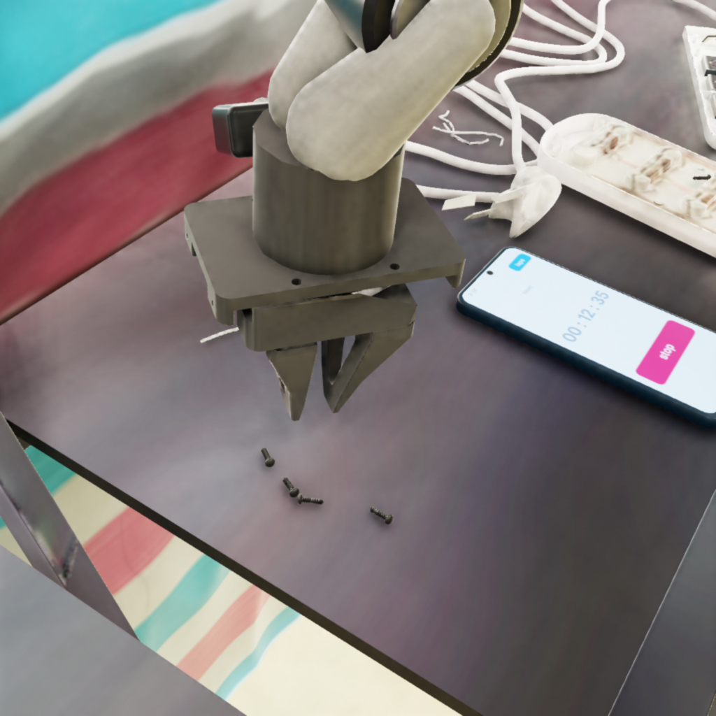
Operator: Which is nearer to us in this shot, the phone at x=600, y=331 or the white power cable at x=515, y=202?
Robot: the phone
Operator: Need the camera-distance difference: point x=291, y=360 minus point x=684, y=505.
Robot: -81 mm
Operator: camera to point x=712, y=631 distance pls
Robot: 397 mm
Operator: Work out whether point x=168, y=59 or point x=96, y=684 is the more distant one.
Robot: point x=168, y=59
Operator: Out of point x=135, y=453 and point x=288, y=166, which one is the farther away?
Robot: point x=135, y=453
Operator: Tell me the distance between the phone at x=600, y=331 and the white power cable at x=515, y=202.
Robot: 126 mm
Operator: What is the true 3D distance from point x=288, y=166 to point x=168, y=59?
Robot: 251 mm
